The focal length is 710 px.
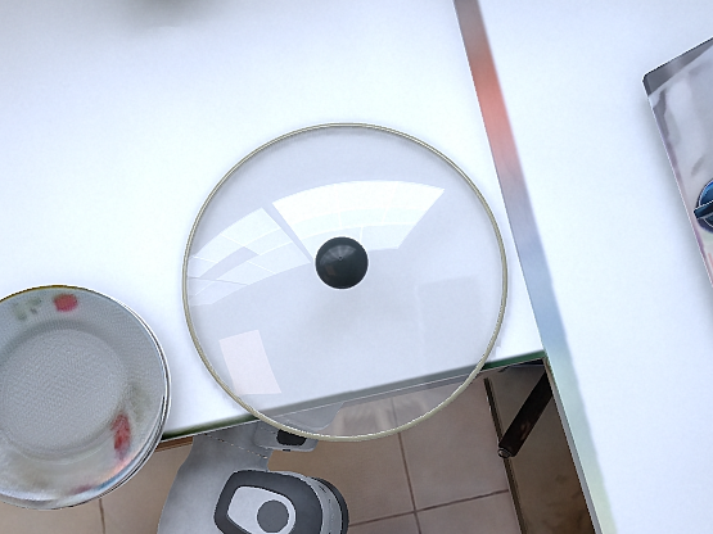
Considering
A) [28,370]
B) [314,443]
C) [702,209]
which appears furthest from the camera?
[314,443]

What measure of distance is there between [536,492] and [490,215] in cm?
76.3

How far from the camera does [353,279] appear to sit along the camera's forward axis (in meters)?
0.630

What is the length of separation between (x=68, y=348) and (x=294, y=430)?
22.9cm

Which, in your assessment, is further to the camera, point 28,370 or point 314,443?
point 314,443

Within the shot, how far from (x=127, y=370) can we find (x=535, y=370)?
85.8 centimetres

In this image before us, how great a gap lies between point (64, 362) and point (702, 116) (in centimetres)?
64.5

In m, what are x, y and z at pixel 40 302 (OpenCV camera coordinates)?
(-0.294, 0.034, 0.673)

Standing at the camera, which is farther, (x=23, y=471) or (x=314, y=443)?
(x=314, y=443)

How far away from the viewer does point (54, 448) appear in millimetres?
662

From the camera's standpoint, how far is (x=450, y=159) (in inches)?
28.28

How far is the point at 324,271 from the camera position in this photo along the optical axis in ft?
2.069

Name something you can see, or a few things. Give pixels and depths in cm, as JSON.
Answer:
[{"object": "plate", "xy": [40, 428], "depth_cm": 66.6}, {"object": "large glass lid", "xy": [290, 317], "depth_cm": 66.2}]

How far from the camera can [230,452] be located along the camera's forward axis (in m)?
0.745

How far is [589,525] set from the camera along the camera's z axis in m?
1.253

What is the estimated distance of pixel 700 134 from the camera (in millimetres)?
658

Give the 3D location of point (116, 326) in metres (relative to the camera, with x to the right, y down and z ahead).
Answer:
(-0.224, 0.056, 0.671)

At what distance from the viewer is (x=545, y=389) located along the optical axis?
42.33 inches
